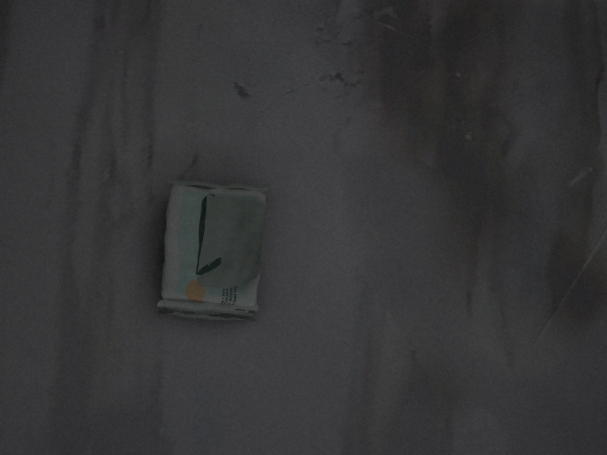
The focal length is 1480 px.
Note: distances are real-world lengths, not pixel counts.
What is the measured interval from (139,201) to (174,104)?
0.10m

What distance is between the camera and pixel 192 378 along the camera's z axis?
131.0 cm

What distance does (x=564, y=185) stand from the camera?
54.16 inches

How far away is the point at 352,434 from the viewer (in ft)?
4.27

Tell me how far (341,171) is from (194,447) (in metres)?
0.29

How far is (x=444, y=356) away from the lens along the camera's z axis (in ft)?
4.34

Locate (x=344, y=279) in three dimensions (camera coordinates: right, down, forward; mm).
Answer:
(37, 47, 1341)

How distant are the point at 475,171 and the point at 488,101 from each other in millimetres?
72

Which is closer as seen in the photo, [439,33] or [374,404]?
[374,404]

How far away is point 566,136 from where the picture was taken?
1390 millimetres

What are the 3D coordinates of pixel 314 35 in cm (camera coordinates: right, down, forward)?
(1.0, -18.3, 141.0)

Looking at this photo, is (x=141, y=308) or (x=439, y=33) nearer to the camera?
(x=141, y=308)

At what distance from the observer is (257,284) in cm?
129.0

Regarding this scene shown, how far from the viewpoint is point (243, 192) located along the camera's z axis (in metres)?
1.31

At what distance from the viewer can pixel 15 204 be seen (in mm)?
1350

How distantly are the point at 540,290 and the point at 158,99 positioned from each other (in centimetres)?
39.6

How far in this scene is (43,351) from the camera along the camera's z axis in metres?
1.31

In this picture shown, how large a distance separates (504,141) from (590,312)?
18.0 cm

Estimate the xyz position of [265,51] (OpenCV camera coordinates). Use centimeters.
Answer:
(-3.6, -16.7, 140.3)

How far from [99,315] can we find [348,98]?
31.0cm
